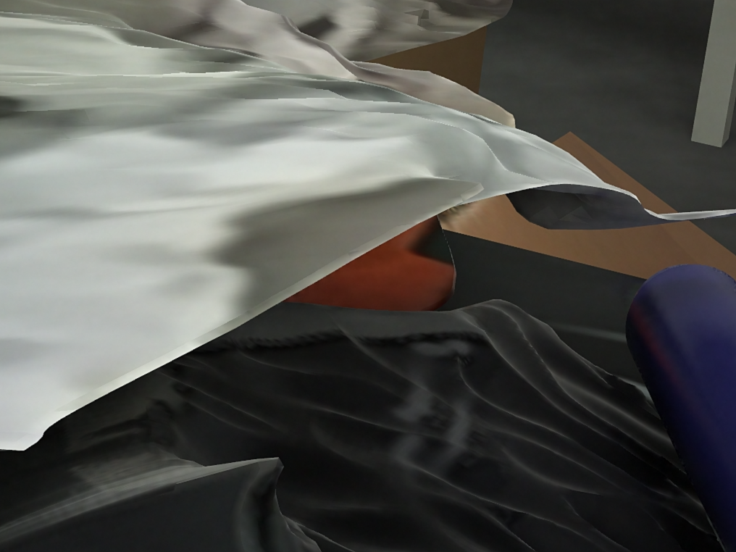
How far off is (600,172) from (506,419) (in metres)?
0.524

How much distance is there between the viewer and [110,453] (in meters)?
0.408

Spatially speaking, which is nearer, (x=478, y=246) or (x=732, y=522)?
(x=732, y=522)

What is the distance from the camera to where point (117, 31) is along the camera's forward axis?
2.010 ft

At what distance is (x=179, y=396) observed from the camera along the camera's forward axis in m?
0.439

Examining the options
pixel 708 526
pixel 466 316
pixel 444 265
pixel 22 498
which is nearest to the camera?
pixel 22 498

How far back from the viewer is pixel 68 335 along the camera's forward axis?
42.0 centimetres

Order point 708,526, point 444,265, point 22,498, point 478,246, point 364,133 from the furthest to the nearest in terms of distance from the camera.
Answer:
point 478,246, point 444,265, point 708,526, point 364,133, point 22,498

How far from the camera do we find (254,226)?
1.469 feet

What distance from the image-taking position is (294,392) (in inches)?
19.01

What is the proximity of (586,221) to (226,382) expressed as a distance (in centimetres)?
10.6

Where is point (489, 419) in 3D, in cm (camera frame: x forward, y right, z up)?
(50.8, 2.6, -3.1)

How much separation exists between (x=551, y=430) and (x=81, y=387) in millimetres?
144

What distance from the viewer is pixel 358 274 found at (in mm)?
622

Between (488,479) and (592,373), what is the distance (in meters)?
0.104

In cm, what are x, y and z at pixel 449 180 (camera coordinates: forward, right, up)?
(45.7, 1.6, 1.9)

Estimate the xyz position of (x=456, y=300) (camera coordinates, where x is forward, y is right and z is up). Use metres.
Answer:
(0.645, 0.025, -0.007)

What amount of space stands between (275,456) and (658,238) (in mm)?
580

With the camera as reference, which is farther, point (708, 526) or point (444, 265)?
point (444, 265)

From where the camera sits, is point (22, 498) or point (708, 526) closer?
point (22, 498)

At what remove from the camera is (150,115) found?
49.7cm

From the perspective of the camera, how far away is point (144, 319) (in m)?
0.423

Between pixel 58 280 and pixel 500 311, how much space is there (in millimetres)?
164
